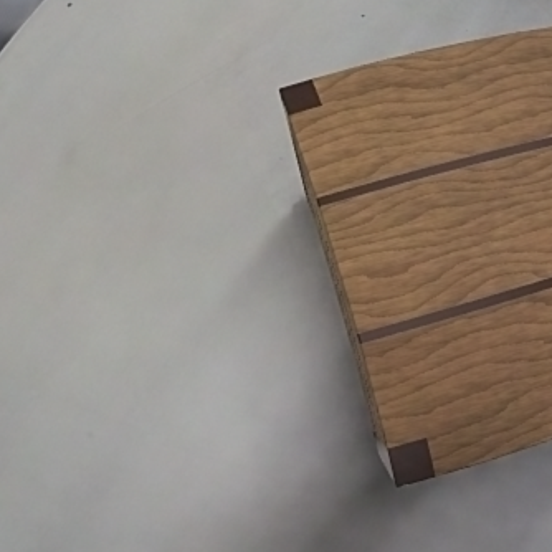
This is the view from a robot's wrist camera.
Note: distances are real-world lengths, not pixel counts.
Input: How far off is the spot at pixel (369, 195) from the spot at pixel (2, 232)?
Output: Approximately 23.2cm
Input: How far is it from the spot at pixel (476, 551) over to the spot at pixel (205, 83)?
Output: Approximately 28.5cm
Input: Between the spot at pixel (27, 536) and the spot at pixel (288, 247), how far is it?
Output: Approximately 21.3cm
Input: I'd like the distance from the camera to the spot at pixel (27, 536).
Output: Approximately 24.8cm
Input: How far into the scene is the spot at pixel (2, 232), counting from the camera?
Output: Approximately 29.2cm
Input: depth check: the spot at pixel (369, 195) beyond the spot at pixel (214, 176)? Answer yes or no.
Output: No
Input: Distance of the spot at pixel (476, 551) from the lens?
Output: Approximately 21.9cm
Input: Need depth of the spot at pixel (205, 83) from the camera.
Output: Approximately 29.4cm
